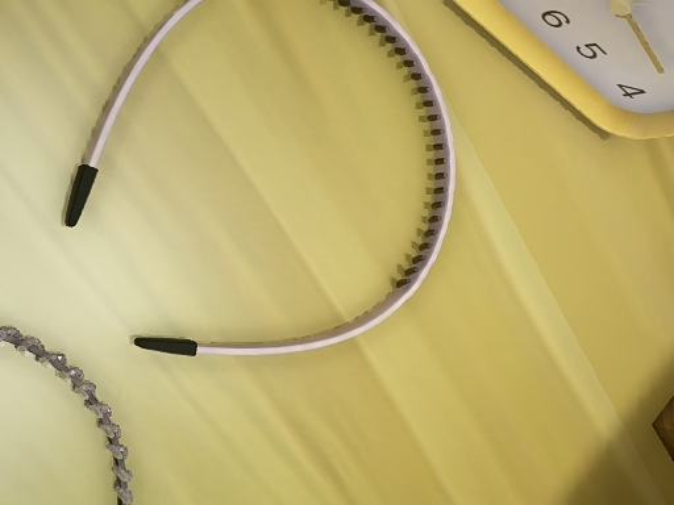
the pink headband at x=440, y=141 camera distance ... 317mm
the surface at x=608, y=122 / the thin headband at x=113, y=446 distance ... 253mm
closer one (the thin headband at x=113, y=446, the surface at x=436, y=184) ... the thin headband at x=113, y=446
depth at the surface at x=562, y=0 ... 306mm
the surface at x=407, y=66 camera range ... 306mm
